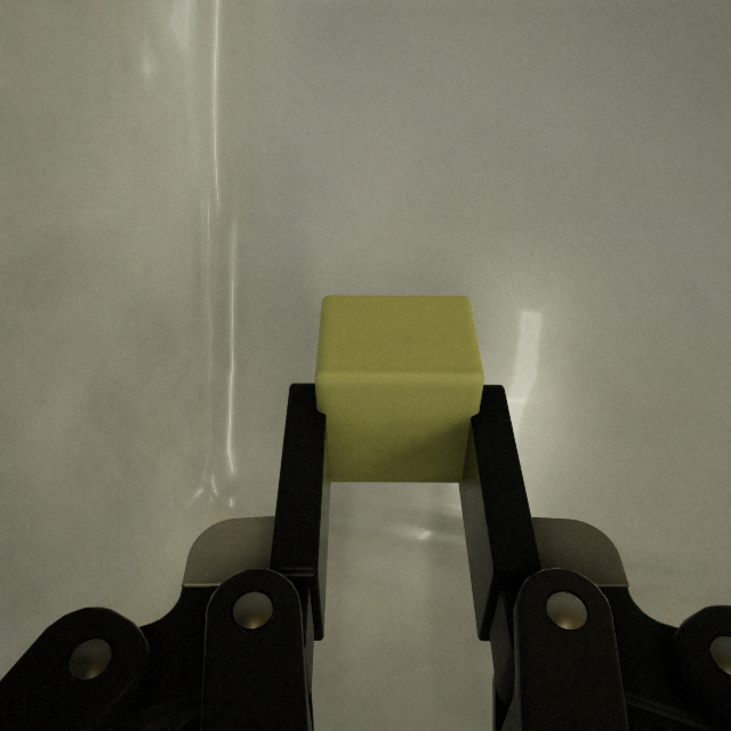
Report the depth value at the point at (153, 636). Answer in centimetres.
approx. 8.8 centimetres
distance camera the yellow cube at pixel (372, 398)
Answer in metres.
approx. 0.111 metres
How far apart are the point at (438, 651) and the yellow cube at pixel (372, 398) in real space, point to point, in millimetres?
approx. 111 millimetres
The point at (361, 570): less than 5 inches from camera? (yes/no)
no
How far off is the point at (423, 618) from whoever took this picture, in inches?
approx. 7.8 inches
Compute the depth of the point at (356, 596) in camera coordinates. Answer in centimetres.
approx. 20.3 centimetres
